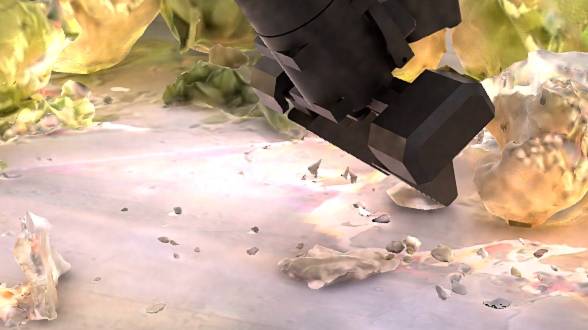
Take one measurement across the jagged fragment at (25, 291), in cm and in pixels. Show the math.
Real span ≈ 4.8 cm
Opposite edges: (7, 326), (50, 245)
Span in pixels = √((50 − 7)² + (326 − 245)²) = 92 px
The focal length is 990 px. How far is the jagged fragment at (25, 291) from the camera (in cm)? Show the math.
Distance = focal length × real span ÷ span in pixels = 990 × 4.8 ÷ 92 = 51.7 cm
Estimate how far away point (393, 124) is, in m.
0.529
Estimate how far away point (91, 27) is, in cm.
91.6
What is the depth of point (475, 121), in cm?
52.9
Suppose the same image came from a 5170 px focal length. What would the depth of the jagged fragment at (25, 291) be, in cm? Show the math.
Distance = focal length × real span ÷ span in pixels = 5170 × 4.8 ÷ 92 = 269.7 cm
